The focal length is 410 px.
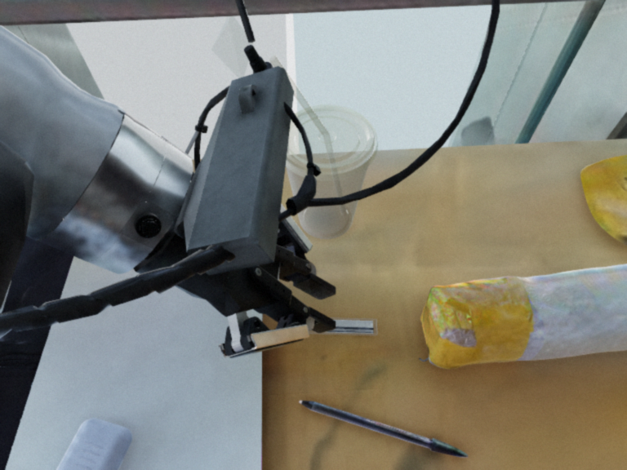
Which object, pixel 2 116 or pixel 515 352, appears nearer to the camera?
pixel 2 116

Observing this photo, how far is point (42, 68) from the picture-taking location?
0.641 feet

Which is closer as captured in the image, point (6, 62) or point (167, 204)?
point (6, 62)

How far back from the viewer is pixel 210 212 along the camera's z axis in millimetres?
200

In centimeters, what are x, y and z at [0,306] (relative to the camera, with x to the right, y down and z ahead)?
(-13.0, 3.0, 17.1)

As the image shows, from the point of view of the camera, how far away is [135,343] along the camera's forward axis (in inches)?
15.01

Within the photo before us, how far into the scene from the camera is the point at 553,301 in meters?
0.353

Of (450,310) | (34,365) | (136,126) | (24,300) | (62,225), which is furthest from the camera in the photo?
(24,300)

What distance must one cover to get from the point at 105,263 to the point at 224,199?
0.287 feet

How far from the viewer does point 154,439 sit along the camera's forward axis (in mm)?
336

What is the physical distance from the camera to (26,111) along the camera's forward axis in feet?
0.605

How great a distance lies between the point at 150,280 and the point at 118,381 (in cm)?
24.5

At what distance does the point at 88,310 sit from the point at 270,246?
79 mm

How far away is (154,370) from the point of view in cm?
36.7

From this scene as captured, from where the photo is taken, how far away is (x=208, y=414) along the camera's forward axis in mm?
348

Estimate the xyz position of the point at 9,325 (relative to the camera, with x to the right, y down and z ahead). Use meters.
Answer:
(-0.110, 0.033, 0.149)

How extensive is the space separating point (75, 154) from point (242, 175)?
0.080 metres
